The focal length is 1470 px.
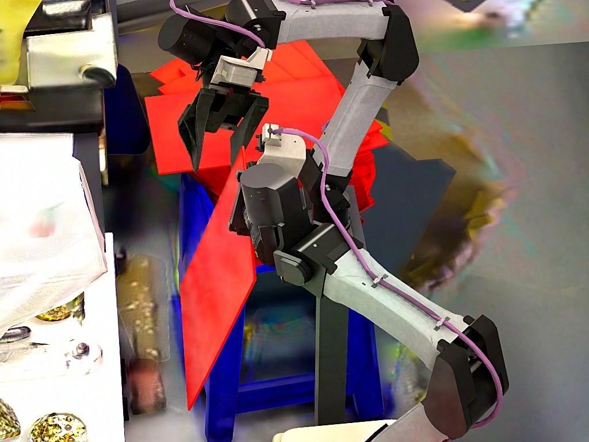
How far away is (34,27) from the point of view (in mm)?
2943

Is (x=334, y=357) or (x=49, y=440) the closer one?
(x=49, y=440)

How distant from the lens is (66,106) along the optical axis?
107.02 inches

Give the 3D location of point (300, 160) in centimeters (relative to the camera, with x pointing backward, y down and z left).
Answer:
(-191.8, -7.8, -0.8)

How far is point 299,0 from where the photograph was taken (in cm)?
220.3

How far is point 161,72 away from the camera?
9.466ft

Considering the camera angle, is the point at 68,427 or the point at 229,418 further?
the point at 229,418

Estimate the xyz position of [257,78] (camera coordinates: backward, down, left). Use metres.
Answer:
(-2.102, -0.203, 0.052)

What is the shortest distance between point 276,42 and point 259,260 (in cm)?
68.2

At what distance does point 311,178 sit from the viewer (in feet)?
7.935

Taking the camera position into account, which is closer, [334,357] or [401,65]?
[401,65]

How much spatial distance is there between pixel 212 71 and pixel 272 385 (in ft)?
3.560

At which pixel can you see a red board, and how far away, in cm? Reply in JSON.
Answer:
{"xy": [227, 288], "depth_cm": 208.7}

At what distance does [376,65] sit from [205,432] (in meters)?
1.143

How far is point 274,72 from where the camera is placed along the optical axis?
2.866 metres

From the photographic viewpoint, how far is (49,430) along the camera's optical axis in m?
2.186

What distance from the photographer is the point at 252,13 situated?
2.165 meters

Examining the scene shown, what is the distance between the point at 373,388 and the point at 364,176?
0.537m
